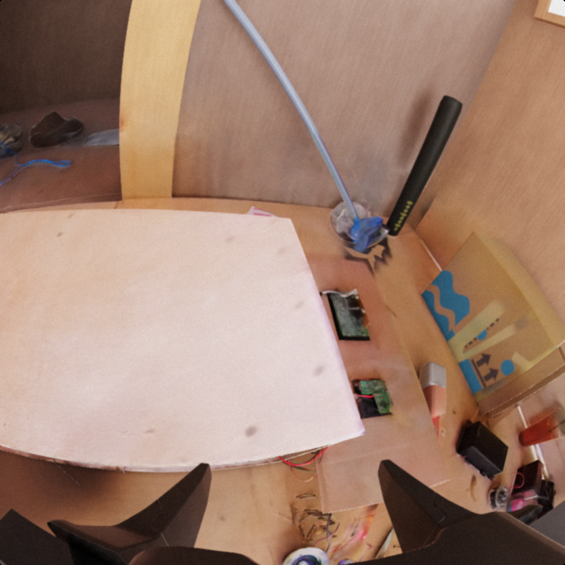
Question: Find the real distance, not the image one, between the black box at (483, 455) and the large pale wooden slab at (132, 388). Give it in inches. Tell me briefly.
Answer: Looks like 27.7 in.

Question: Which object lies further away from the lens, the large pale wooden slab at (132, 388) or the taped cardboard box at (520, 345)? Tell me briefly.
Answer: Probably the taped cardboard box.

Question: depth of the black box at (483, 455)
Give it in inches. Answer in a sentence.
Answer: The black box at (483, 455) sits about 16.6 in away.

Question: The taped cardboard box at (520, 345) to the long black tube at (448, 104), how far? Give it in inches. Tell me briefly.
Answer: About 26.8 in.

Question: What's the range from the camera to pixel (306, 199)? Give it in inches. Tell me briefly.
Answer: Maybe 37.3 in.

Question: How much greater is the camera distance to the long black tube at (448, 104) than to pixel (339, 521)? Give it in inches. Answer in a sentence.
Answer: I'd say 9.1 in.

